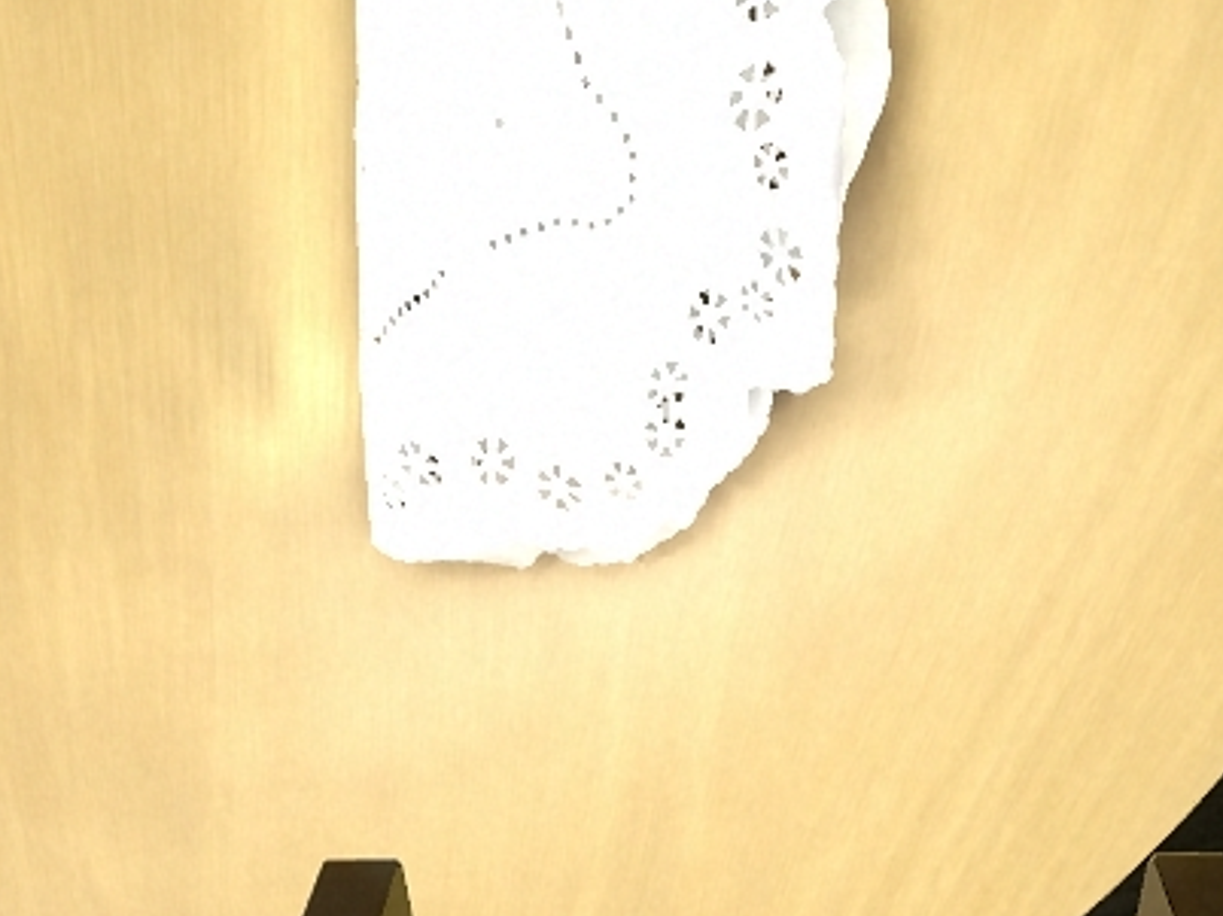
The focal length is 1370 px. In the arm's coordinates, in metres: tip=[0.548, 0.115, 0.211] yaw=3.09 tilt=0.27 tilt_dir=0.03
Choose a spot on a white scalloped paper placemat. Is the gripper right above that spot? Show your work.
White scalloped paper placemat: at (564, 202)
Going straight down, the gripper lands at: (1004, 277)
Error right in the picture: about -0.093 m
Error up in the picture: about 0.011 m
Picture right, in the arm's axes = (cos(yaw), sin(yaw)) = (cos(3.09), sin(3.09)) = (-0.999, 0.052)
Picture up, in the arm's axes = (-sin(yaw), cos(yaw)) = (-0.052, -0.999)
Move = error right * picture right + error up * picture up = -0.093 * (-0.999, 0.052) + 0.011 * (-0.052, -0.999) = (0.092, -0.016) m
Goal = tip + move = (0.548, 0.115) + (0.092, -0.016) = (0.640, 0.099) m
Length of the move = sqrt(0.092^2 + (-0.016)^2) = 0.093 m
Lined up (within 0.02 m)? 0.093 >= 0.02, so no
